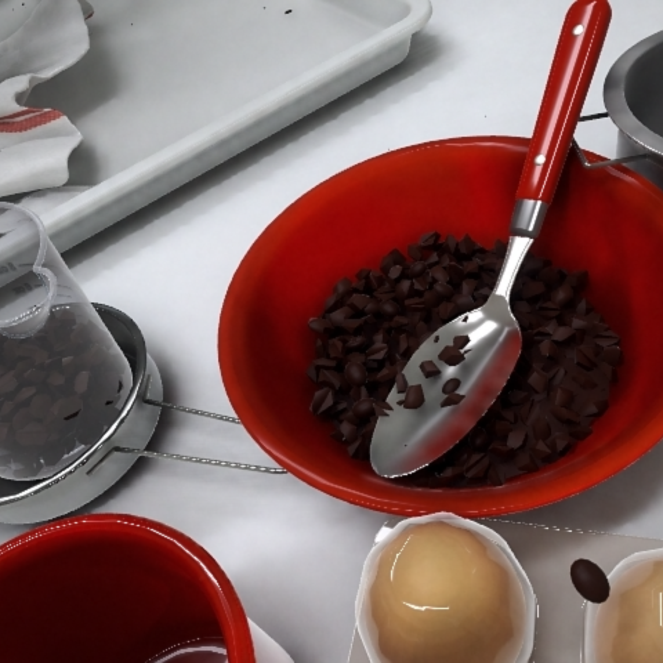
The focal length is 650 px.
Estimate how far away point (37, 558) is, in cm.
15.9
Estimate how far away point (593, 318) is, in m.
0.247
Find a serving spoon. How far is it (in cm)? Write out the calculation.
Position in the image: (493, 369)
Edge pixels: (408, 473), (593, 75)
Size in the image = √((593 − 408)² + (473 − 75)²) = 439 px
Physical size ≈ 16.0 cm
Distance from the camera = focal length × physical size ÷ size in the image = 650 × 16.0 ÷ 439 = 23.7 cm
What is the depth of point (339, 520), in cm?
23.1
